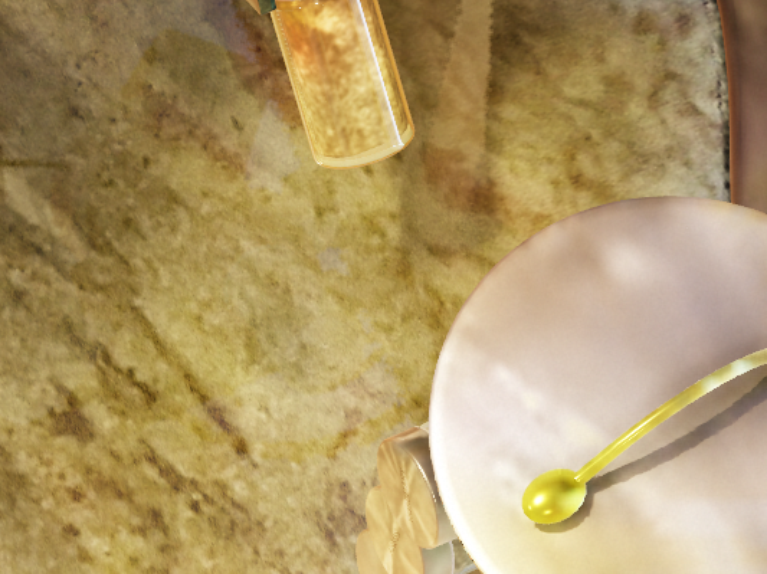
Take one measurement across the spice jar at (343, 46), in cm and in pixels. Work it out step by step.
Actual size ≈ 4.4 cm
Endpoints: (285, 63), (386, 34)
Size in pixels = sqrt((386 - 285)^2 + (63 - 34)^2) = 105 px
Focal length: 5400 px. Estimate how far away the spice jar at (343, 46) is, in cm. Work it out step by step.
Depth = focal length * actual size / size in pixels = 5400 * 4.4 / 105 = 226.3 cm
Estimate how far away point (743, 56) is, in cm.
239.6
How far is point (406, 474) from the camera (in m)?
2.011
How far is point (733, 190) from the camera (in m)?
2.383
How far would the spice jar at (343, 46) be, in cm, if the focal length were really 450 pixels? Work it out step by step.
Depth = focal length * actual size / size in pixels = 450 * 4.4 / 105 = 18.9 cm
